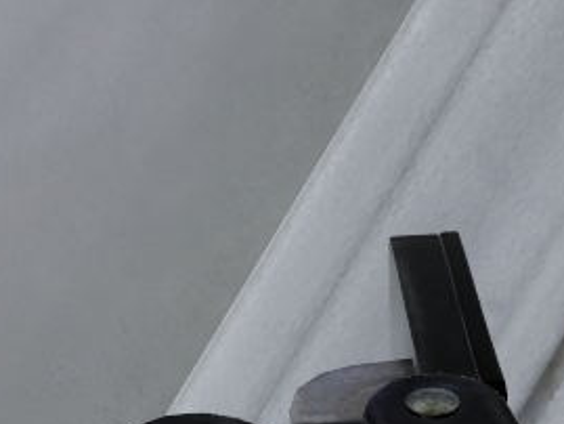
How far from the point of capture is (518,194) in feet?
0.93

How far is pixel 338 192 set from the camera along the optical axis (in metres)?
0.28

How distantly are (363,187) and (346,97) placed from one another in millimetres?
22

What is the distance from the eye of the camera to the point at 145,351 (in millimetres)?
287

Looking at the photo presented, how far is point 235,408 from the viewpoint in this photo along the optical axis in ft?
0.90

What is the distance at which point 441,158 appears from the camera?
0.918ft

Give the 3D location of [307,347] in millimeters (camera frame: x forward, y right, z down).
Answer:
(278, 5, 25)

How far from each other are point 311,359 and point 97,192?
52mm

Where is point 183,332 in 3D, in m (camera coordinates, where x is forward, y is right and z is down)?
(0.287, -0.019, 0.023)

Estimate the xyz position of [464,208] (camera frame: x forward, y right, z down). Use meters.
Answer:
(0.280, 0.034, -0.001)

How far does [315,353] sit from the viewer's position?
0.28 m

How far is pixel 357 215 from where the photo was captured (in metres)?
0.28

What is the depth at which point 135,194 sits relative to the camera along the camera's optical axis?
28.8cm

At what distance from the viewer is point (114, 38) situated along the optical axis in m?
0.29
